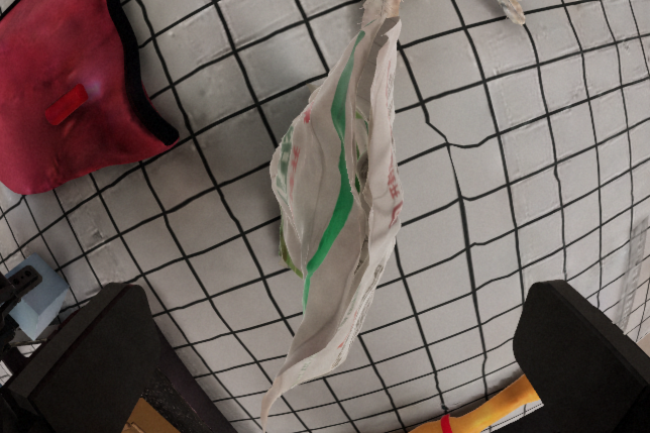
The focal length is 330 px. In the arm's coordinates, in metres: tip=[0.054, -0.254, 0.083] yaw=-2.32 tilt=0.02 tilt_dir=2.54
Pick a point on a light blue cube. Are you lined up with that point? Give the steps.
Light blue cube: pixel (42, 311)
Going straight down, the gripper lands at: (330, 174)
Gap right in the image ≈ -0.243 m
Gap up in the image ≈ -0.100 m
Image right, in the arm's axes = (cos(yaw), sin(yaw)) = (cos(-2.32), sin(-2.32)) = (-0.681, -0.732)
Image up, in the arm's axes = (-sin(yaw), cos(yaw)) = (0.732, -0.681)
Move = gap right · image right + gap up · image up = -0.243 · (-0.681, -0.732) + (-0.100) · (0.732, -0.681) = (0.092, 0.246) m
Target = tip + move = (0.054, -0.254) + (0.092, 0.246) = (0.146, -0.008) m
Length of the move = √(0.092² + 0.246²) = 0.263 m
Lined up (within 0.02 m)? 0.263 ≥ 0.02, so no
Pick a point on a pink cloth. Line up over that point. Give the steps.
Pink cloth: pixel (23, 62)
Going straight down, the gripper lands at: (330, 174)
Gap right in the image ≈ -0.235 m
Gap up in the image ≈ 0.102 m
Image right, in the arm's axes = (cos(yaw), sin(yaw)) = (cos(-2.32), sin(-2.32)) = (-0.681, -0.732)
Image up, in the arm's axes = (-sin(yaw), cos(yaw)) = (0.732, -0.681)
Move = gap right · image right + gap up · image up = -0.235 · (-0.681, -0.732) + 0.102 · (0.732, -0.681) = (0.235, 0.103) m
Target = tip + move = (0.054, -0.254) + (0.235, 0.103) = (0.289, -0.151) m
Length of the move = √(0.235² + 0.103²) = 0.257 m
Lined up to begin with (within 0.02 m)? 0.257 ≥ 0.02, so no
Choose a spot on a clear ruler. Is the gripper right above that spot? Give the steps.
Clear ruler: pixel (629, 273)
Going straight down, the gripper lands at: (330, 174)
Gap right in the image ≈ 0.316 m
Gap up in the image ≈ -0.096 m
Image right, in the arm's axes = (cos(yaw), sin(yaw)) = (cos(-2.32), sin(-2.32)) = (-0.681, -0.732)
Image up, in the arm's axes = (-sin(yaw), cos(yaw)) = (0.732, -0.681)
Move = gap right · image right + gap up · image up = 0.316 · (-0.681, -0.732) + (-0.096) · (0.732, -0.681) = (-0.285, -0.166) m
Target = tip + move = (0.054, -0.254) + (-0.285, -0.166) = (-0.231, -0.420) m
Length of the move = √((-0.285)² + (-0.166)²) = 0.330 m
Lined up (within 0.02 m)? 0.330 ≥ 0.02, so no
